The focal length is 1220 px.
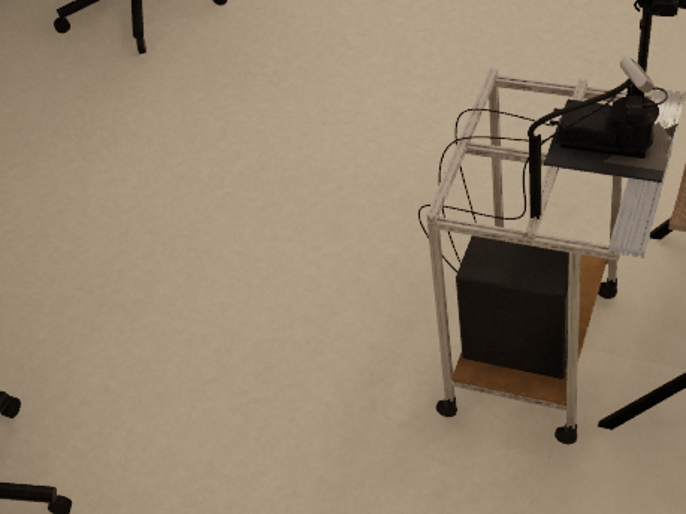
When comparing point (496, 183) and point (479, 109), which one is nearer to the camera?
point (479, 109)

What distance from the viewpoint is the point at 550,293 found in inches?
105.82

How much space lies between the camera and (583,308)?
9.958 feet

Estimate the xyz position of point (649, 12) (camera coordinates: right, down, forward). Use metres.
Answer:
(0.582, -0.464, 2.307)

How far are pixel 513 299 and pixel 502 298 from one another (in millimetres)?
24

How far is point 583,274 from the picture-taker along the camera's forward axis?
3112 mm

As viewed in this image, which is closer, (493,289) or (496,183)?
(493,289)

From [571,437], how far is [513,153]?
2.397ft

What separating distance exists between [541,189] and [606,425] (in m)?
0.730

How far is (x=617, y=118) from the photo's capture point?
2522 millimetres

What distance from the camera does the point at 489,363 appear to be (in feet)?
9.660

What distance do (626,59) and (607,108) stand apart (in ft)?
1.117

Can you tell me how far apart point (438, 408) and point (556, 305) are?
49.8 cm

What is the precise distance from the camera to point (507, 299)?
9.013 feet

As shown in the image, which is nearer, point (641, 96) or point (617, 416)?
point (641, 96)

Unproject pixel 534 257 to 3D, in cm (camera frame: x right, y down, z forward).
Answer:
(43.3, 0.1, 276.5)

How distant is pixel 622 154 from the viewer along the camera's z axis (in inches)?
101.64

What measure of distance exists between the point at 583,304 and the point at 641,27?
2.890 ft

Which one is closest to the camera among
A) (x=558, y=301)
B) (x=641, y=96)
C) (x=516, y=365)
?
(x=641, y=96)

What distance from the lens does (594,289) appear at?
3074 mm

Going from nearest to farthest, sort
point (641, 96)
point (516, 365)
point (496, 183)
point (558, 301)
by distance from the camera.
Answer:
point (641, 96) < point (558, 301) < point (516, 365) < point (496, 183)

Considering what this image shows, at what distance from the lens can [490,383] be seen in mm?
2913

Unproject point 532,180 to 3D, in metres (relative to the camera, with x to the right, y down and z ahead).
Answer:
(0.377, -0.153, 2.423)
